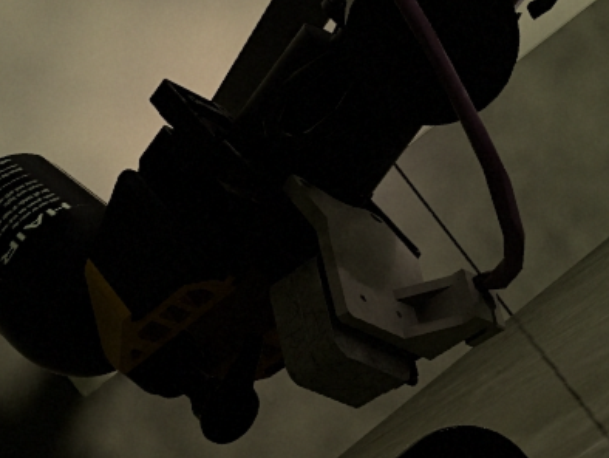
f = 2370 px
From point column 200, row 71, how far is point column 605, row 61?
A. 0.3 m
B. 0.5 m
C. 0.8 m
B. 0.5 m
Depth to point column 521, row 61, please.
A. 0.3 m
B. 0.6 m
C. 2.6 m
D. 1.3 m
C. 2.6 m
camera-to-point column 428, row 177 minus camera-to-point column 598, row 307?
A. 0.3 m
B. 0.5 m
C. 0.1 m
B. 0.5 m
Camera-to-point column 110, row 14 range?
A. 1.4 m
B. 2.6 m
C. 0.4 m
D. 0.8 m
B. 2.6 m
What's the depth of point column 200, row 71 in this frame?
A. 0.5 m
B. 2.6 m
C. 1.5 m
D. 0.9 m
B. 2.6 m
